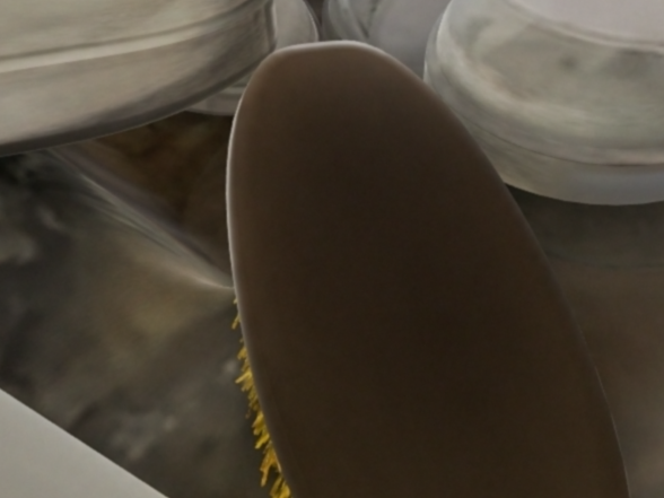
Work out how far pixel column 14, row 119 is from the camera's viewpoint. Roughly is fine. Tell me briefly.
Close to 5 in.
distance camera pixel column 181, row 181
Roughly is fine. Answer in a sentence.
I'd estimate 9 in.
Can you estimate how far pixel column 14, row 119 is from pixel column 299, row 278? Roughly is fine. Tell me briefly.
Just about 4 in.
Which one is farther, camera-wise: pixel column 373, row 50 or pixel column 551, row 351? Answer in a sentence.
Pixel column 373, row 50 sits farther back.
